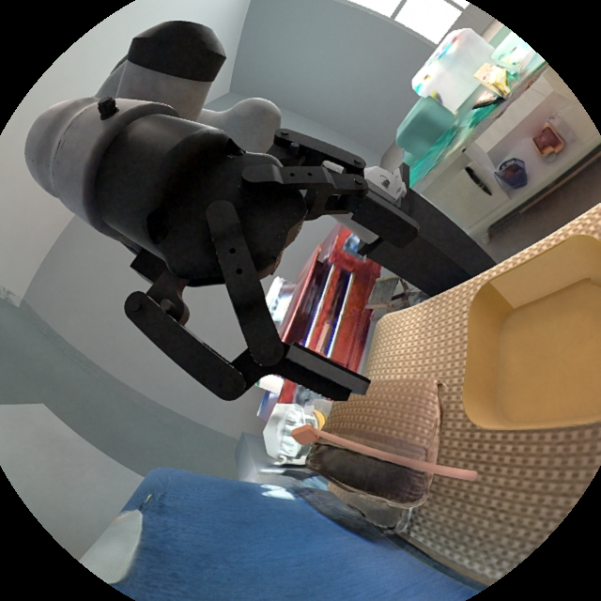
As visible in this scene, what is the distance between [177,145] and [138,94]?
0.468ft

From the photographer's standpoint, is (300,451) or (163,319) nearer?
(163,319)

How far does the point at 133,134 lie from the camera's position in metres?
0.07

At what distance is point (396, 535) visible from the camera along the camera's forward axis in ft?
0.70

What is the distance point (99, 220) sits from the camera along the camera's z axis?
9.3cm

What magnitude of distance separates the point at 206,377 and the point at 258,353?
0.02 m

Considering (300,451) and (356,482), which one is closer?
(356,482)

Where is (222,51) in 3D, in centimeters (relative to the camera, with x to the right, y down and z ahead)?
(-7.1, -22.7, 11.9)

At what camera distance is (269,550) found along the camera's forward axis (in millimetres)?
174

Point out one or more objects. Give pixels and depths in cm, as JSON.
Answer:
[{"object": "white patterned packet", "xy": [446, 82], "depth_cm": 42.5}, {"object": "long pink stick", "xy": [309, 435], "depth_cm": 38.1}, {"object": "stool", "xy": [386, 285], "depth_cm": 110.7}]

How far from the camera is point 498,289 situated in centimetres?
23.2

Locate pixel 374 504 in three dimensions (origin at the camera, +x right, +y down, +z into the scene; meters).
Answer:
(0.134, 0.371, 0.301)

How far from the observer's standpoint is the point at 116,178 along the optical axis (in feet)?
0.24

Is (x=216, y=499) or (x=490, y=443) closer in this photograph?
(x=490, y=443)

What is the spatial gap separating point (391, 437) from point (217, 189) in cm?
34.4

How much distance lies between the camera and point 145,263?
144 mm

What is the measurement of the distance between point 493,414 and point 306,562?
0.29 metres

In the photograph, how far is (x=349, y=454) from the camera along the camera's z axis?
1.012ft
